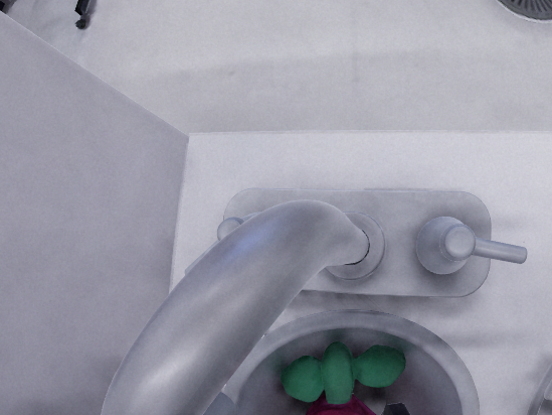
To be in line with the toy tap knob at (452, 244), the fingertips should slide 7.4 cm right.
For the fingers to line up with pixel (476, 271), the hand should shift 11.2 cm right.
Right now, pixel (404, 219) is 12.0 cm from the gripper tips.
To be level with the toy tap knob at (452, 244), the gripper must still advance 1.1 cm.
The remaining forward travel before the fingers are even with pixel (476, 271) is 4.7 cm.
